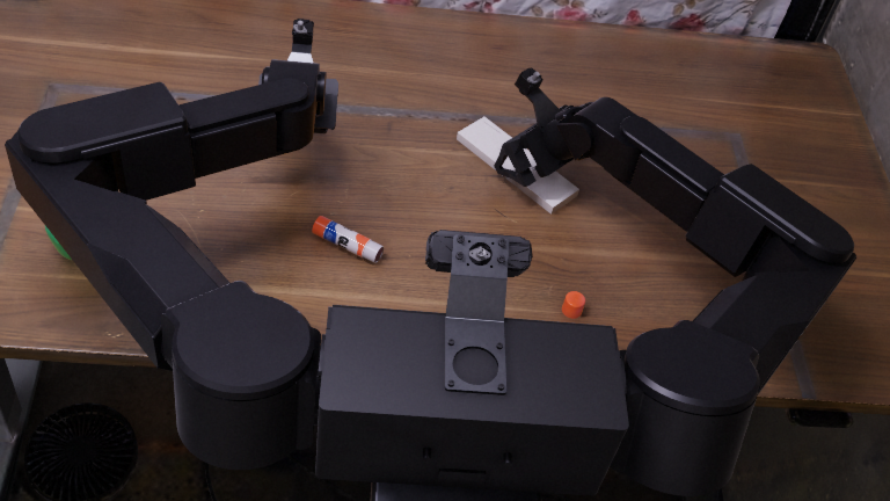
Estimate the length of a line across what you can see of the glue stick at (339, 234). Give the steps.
Physical size ≈ 9.9 cm
Endpoints: (314, 222), (381, 255)
Apparent size = √((381 − 314)² + (255 − 222)²) = 75 px
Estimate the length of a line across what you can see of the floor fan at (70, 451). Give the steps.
Physical size ≈ 21.1 cm
Endpoints: (25, 451), (137, 451)
Apparent size = 137 − 25 = 112 px
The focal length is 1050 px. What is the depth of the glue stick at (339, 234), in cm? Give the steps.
Depth = focal length × physical size / apparent size = 1050 × 9.9 / 75 = 138.6 cm
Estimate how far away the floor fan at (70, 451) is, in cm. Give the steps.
Depth = focal length × physical size / apparent size = 1050 × 21.1 / 112 = 197.8 cm
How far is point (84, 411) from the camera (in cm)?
206.8
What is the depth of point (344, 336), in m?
0.910
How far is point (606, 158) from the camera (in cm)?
135.5
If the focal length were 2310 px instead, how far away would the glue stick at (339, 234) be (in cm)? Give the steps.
Depth = focal length × physical size / apparent size = 2310 × 9.9 / 75 = 304.9 cm
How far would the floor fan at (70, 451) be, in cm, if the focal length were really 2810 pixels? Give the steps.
Depth = focal length × physical size / apparent size = 2810 × 21.1 / 112 = 529.4 cm
